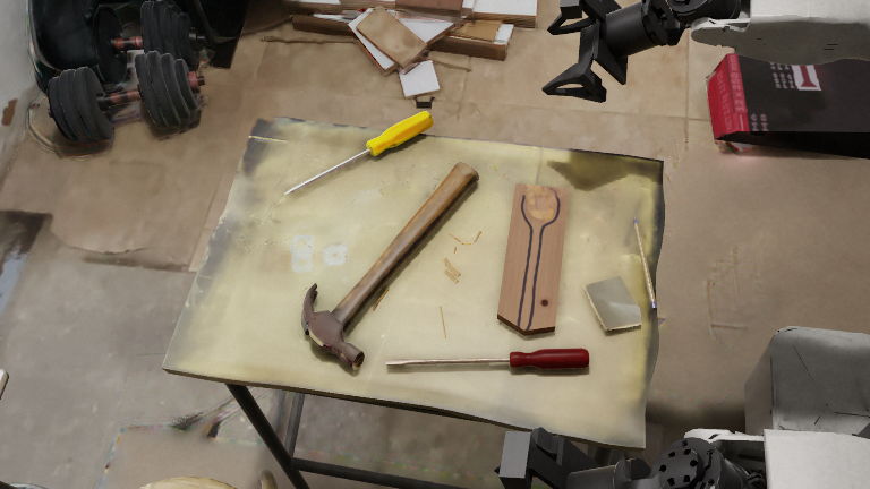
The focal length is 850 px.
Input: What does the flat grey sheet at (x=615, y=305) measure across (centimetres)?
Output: 5.4
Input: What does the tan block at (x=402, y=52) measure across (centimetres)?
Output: 9.5
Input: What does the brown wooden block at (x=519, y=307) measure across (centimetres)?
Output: 7.2
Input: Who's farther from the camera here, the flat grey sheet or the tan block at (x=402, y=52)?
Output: tan block
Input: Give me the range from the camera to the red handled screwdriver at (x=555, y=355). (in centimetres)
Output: 101.1
